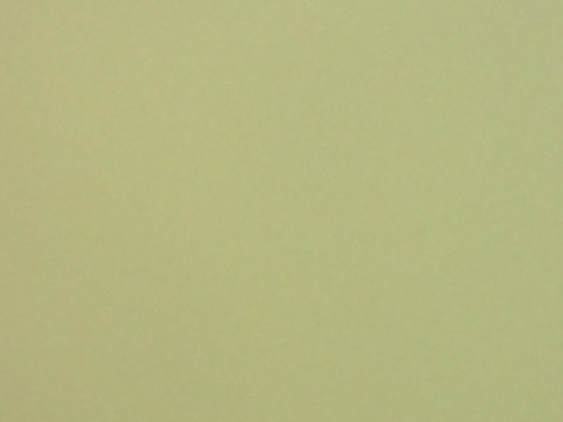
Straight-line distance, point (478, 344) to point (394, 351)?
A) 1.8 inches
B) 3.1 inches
A)
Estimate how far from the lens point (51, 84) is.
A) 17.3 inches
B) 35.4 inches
B)
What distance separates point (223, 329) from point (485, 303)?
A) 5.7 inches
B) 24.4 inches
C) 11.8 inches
A)
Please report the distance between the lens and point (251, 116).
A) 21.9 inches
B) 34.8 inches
B)
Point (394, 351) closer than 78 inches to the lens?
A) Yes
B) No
A)
